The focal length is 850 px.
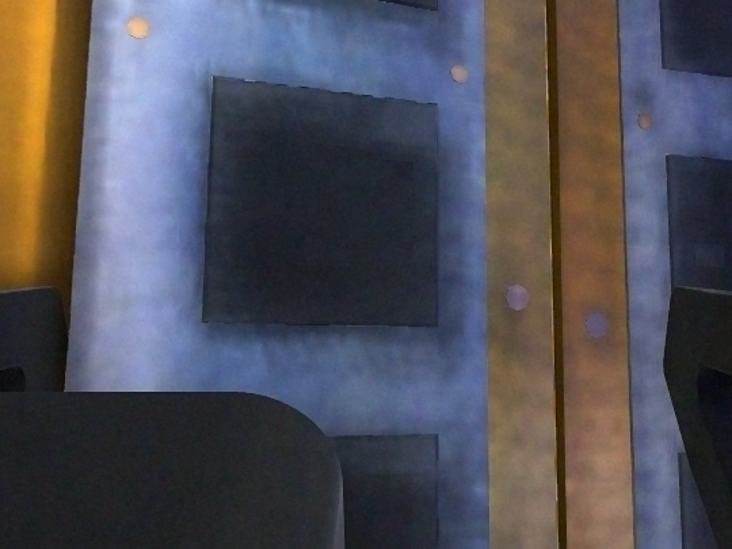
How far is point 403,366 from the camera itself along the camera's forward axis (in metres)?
0.14

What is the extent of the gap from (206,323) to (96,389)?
0.02 meters

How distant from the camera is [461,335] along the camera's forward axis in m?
0.15

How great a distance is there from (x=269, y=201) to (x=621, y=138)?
7.1 cm

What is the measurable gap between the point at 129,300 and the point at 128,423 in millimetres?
85

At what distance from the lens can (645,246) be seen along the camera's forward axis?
160 millimetres

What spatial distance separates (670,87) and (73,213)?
11.4 centimetres

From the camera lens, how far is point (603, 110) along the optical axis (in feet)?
0.53

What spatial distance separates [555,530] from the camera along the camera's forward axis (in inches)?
5.87

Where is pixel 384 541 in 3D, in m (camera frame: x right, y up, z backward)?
(0.003, -0.042, -0.138)

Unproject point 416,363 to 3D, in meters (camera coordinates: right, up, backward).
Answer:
(0.009, -0.015, -0.143)

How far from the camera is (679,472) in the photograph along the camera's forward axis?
0.16m

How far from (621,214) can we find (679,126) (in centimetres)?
2.3

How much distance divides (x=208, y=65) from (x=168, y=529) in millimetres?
109

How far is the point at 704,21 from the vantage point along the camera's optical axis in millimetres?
168

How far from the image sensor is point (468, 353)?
0.15 metres

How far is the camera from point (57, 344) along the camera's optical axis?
0.424 feet

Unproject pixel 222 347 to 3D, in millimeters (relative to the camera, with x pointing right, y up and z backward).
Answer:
(-22, -11, -133)
